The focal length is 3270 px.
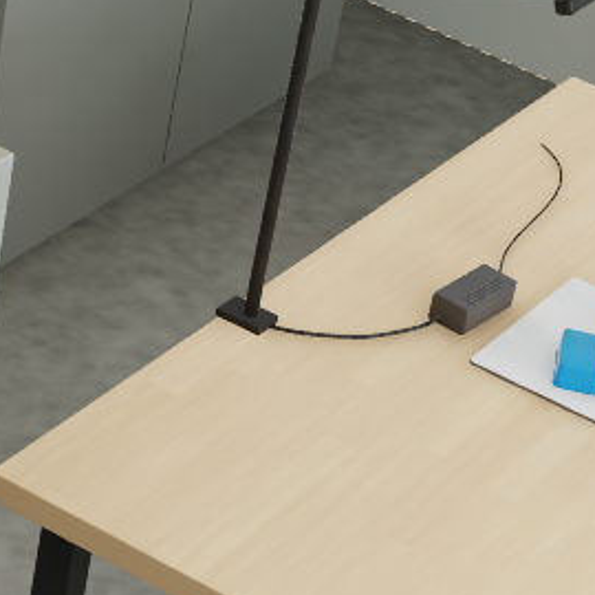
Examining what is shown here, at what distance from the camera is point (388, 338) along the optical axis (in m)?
4.296

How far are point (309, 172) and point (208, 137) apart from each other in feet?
0.695

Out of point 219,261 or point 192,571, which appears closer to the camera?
point 192,571

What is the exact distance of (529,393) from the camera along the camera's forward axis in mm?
4242

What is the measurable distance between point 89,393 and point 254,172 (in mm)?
868

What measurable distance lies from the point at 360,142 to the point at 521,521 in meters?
2.406

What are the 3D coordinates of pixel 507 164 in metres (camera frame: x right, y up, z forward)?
(0.306, 0.194, 4.760)

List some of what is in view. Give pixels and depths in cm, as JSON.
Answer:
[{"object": "dark grey ridged box", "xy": [466, 296], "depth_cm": 433.6}, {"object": "blue rectangular bin", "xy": [580, 358], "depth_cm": 425.7}, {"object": "white board", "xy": [580, 300], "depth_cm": 445.2}]

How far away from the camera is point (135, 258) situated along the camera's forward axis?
5.809 meters

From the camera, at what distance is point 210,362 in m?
4.170

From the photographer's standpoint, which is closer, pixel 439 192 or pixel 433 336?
pixel 433 336

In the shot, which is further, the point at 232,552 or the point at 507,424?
the point at 507,424

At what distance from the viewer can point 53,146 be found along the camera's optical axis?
18.387 ft

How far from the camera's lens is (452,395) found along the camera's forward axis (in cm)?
420.5

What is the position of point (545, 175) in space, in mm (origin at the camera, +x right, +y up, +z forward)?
(360, 177, 4751)

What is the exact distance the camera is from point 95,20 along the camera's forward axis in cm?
554.6

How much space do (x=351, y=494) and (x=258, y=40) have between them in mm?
2275

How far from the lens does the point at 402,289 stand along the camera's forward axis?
14.457 ft
